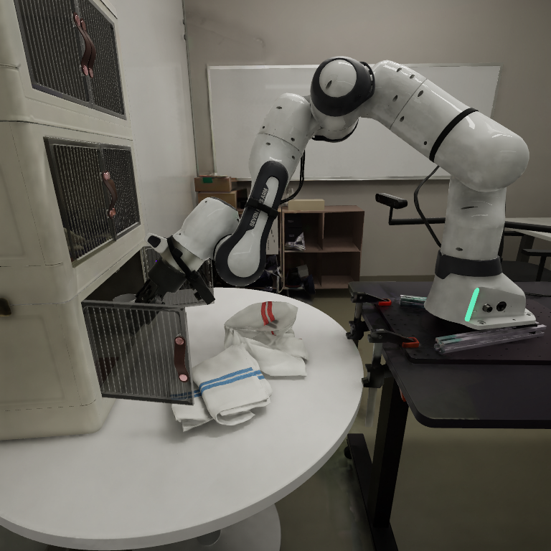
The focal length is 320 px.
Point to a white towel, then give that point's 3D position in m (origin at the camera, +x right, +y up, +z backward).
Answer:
[274, 356], at (-0.003, -0.196, -0.778)

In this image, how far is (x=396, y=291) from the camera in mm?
1016

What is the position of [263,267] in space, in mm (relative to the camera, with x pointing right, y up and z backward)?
(-24, 15, -655)

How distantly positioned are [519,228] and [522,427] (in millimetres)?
787

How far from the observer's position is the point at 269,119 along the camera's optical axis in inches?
26.63

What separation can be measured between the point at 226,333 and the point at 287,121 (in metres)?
0.503

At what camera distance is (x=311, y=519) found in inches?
45.96

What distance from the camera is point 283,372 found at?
0.752 metres

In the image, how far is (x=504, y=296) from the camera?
0.691 m

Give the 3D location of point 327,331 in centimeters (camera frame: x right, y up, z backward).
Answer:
(15.4, -16.7, -95.9)

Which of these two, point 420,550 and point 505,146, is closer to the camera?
point 505,146

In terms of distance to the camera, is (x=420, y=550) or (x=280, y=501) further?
(x=280, y=501)

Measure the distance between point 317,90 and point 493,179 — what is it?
0.353 meters

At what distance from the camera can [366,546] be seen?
108.3cm

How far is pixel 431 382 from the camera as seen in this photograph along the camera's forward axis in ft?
1.983

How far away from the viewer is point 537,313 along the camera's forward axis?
84.6cm

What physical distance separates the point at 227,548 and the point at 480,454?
111.8 cm
